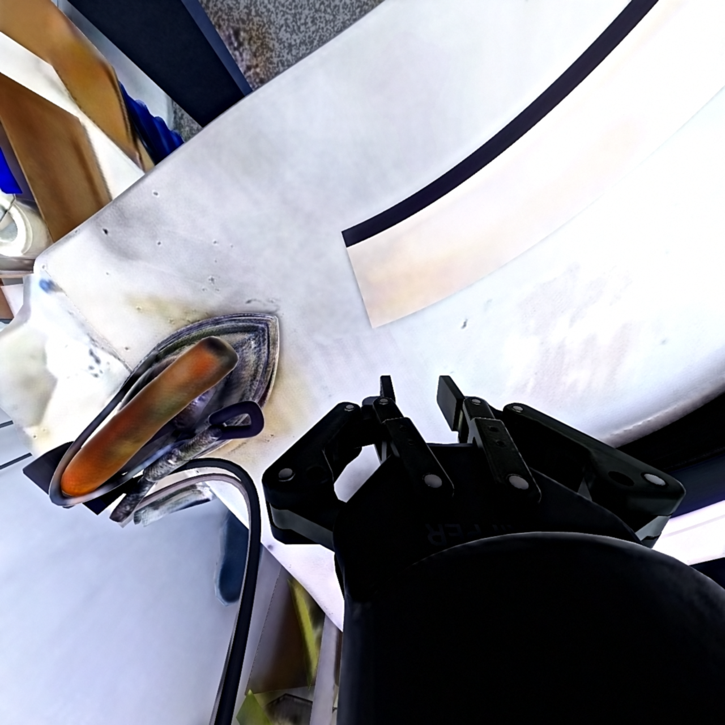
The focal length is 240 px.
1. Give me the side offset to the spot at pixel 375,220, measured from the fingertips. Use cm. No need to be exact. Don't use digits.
Three centimetres left.
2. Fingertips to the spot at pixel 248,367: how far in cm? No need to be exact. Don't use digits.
Twenty centimetres.
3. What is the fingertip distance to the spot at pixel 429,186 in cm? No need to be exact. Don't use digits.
Twenty centimetres.
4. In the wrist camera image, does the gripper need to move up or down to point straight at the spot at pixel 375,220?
Up.
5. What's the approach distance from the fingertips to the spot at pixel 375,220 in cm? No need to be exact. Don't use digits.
Twelve centimetres.
